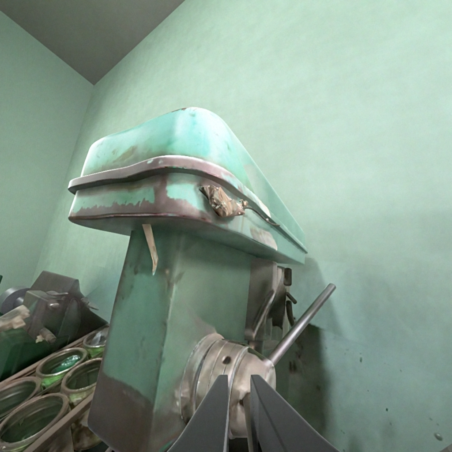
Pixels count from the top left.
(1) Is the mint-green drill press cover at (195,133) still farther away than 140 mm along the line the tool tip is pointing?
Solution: no
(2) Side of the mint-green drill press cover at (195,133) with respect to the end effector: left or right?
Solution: left
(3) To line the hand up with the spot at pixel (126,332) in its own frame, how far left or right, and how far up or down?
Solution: left by 89 mm, then down by 36 mm
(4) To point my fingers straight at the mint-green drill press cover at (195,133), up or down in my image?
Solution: up
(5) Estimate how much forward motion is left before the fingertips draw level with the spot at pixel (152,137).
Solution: 79 mm
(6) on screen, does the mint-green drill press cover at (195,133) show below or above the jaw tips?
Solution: above
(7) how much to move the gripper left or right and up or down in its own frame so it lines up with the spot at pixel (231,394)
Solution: right by 1 mm, then down by 79 mm
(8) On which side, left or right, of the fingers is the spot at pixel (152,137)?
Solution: left
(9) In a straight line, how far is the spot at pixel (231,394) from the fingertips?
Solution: 123 mm
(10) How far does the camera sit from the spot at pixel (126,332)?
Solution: 170 mm
